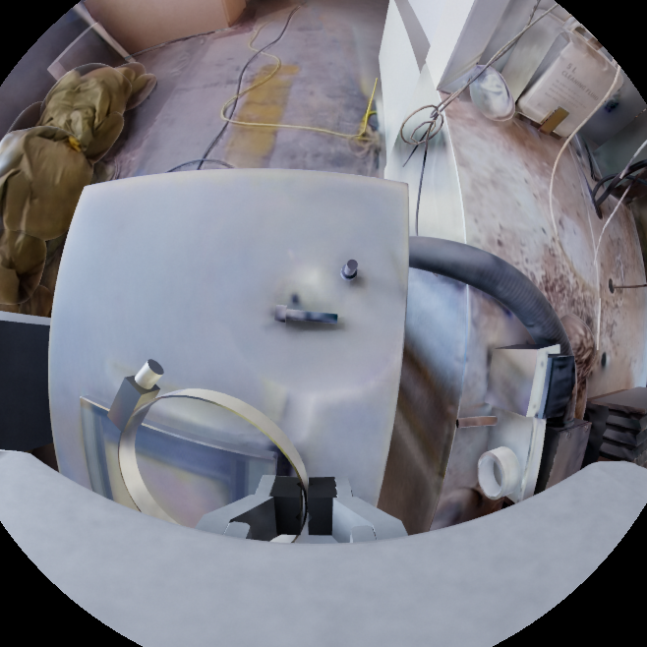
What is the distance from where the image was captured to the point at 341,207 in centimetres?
13.7

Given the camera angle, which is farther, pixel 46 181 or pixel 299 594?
pixel 46 181

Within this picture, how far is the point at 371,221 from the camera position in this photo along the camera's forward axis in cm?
13.7

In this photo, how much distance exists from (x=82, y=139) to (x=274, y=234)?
172.8 cm

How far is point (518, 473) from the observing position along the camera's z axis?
23.5 cm

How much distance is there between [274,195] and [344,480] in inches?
5.67

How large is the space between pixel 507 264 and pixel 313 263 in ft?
0.904

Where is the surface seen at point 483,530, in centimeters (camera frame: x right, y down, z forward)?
(3.4, 4.4, 3.7)

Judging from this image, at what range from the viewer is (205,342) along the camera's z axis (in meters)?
0.132

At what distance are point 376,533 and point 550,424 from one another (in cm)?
39.2

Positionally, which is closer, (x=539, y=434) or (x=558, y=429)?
(x=539, y=434)

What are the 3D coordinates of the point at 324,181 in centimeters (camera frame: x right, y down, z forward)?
(0.1, -8.2, 13.8)

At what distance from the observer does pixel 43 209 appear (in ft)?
2.172

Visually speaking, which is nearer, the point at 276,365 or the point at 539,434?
the point at 276,365

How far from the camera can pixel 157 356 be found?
5.16 inches

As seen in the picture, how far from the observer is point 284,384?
0.132 m

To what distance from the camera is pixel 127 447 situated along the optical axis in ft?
0.272

